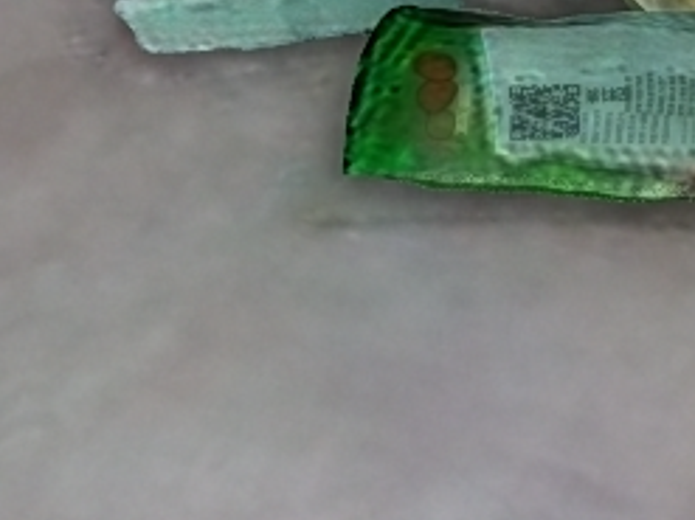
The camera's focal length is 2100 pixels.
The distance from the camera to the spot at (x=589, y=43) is 706mm.
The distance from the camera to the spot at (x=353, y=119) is 702mm.
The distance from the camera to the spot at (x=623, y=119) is 689mm.
